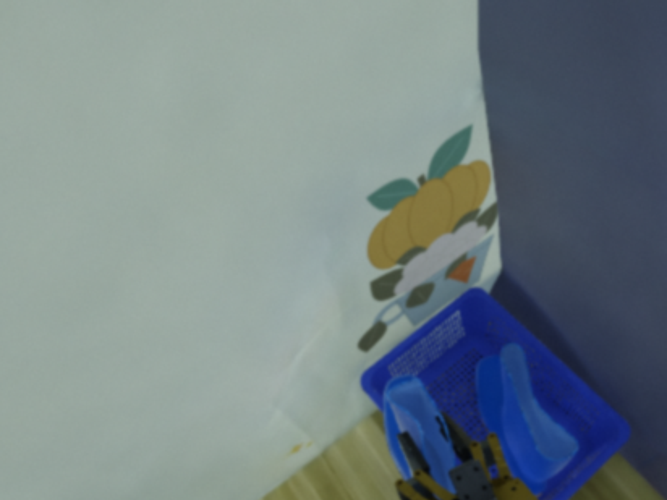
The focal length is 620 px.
How far away from the viewer does the surface at (514,457) sit?
(1) 912 millimetres (2) 1676 millimetres
=> 1
Distance, the surface at (360,470) to the surface at (374,429)?
(1) 152 millimetres (2) 70 millimetres
=> 2
Not the pixel distance, the real one: how far is the surface at (350,445) from the surface at (514,457)?
(1) 278 millimetres (2) 171 millimetres
=> 1
Estimate the distance from the camera to the surface at (350,445).
(1) 2289 millimetres (2) 4986 millimetres (3) 483 millimetres (4) 1051 millimetres
=> 4
